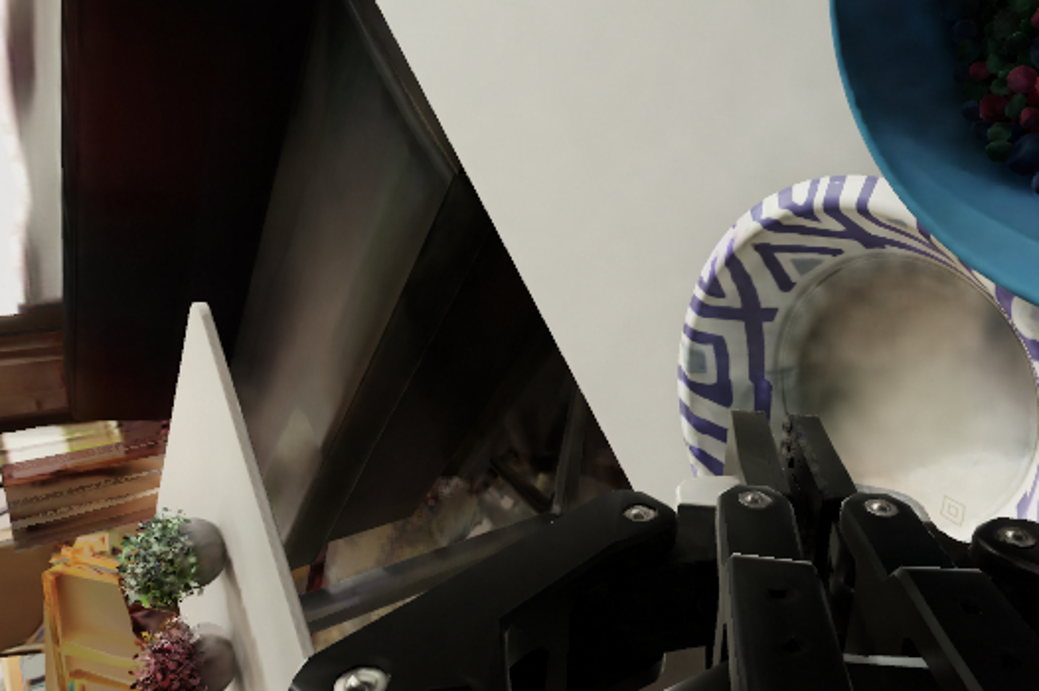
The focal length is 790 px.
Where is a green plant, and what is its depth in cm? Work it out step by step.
Position in the image: (178, 537)
Edges: (154, 515), (187, 599)
Size in pixels = √((187 − 154)² + (599 − 515)²) = 90 px
Real size ≈ 12.8 cm
Distance = focal length × real size / size in pixels = 790 × 12.8 / 90 = 112.4 cm
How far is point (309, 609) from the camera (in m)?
1.252
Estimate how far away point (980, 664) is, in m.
0.084
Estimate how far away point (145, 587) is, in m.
1.078
